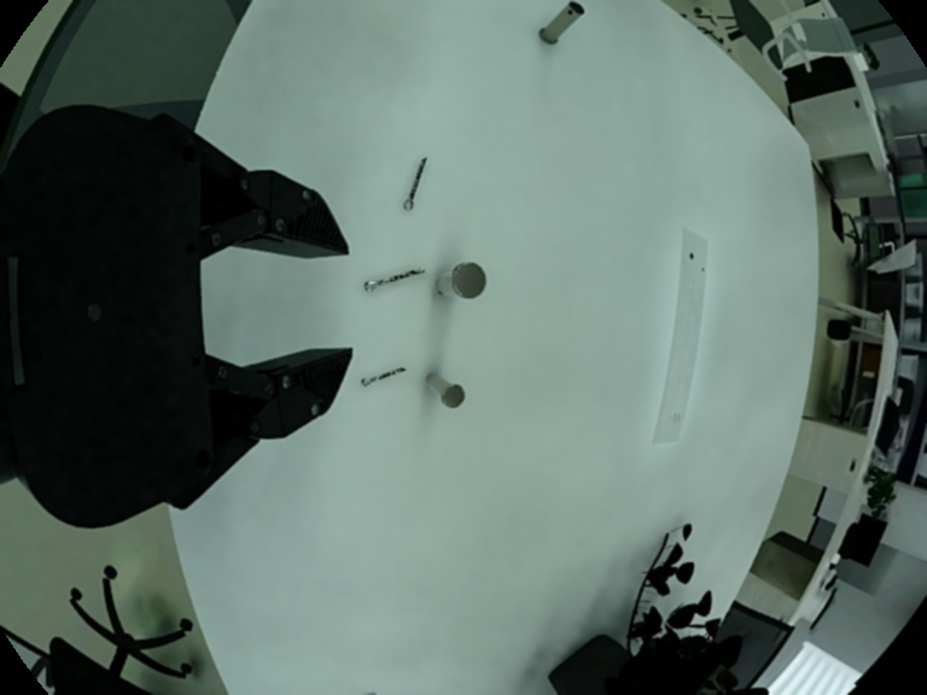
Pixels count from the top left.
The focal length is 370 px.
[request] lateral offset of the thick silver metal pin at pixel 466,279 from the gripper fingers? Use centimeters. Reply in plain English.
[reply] With respect to the gripper tips, the lateral displacement of the thick silver metal pin at pixel 466,279 is 6.3cm to the right.
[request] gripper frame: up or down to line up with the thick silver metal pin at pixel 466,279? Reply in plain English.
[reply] For pointing at the thick silver metal pin at pixel 466,279, the required vertical shift in gripper coordinates is up.
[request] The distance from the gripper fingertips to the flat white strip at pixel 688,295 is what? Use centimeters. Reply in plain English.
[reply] Measured from the fingertips, the flat white strip is 44.2cm away.
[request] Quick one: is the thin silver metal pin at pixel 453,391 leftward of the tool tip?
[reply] No.
